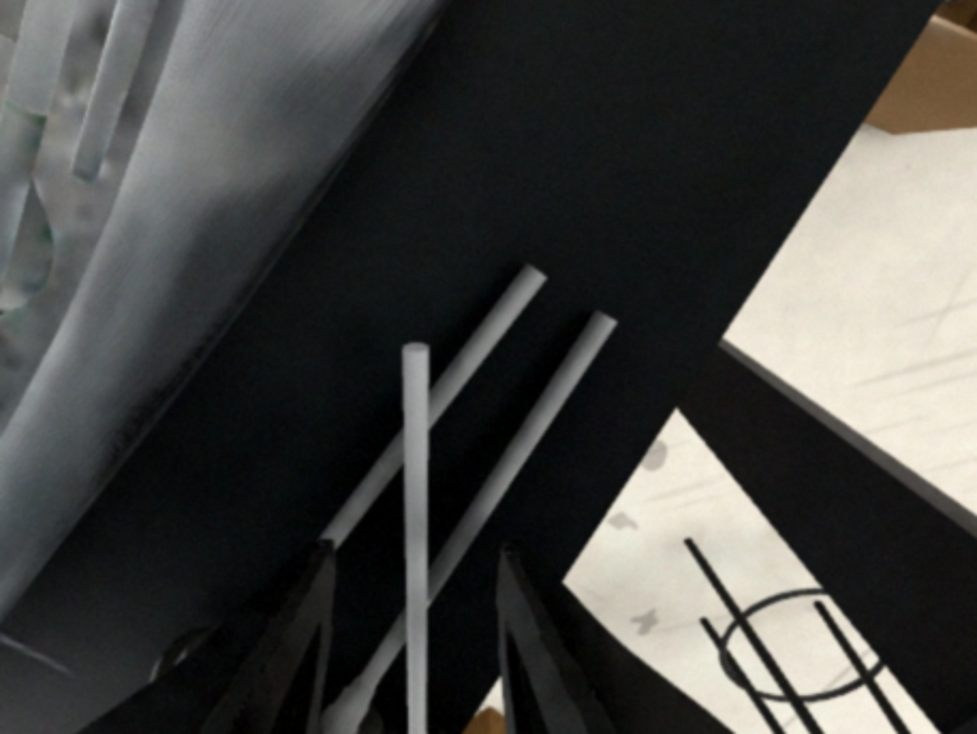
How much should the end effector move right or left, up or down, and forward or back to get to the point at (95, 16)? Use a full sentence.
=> Reaching the point at (95, 16) means the fingers travel 4.6 cm left, 9.4 cm up and 1.5 cm forward.
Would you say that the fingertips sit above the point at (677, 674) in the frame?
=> Yes.
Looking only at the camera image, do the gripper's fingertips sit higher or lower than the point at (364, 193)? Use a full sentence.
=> The gripper's fingertips are lower in the camera image.
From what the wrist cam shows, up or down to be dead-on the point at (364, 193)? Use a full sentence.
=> To be aimed dead at the point at (364, 193), I should move in my camera view up.
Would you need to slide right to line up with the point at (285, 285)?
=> no
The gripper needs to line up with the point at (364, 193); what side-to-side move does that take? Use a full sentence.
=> Seen from the wrist camera, the point at (364, 193) is offset from the fingertips by 0.9 cm left.
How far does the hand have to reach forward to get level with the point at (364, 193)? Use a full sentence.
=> The along-axis distance from the fingertips to the point at (364, 193) works out to 2.2 cm.
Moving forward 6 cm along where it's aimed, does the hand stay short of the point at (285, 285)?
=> no
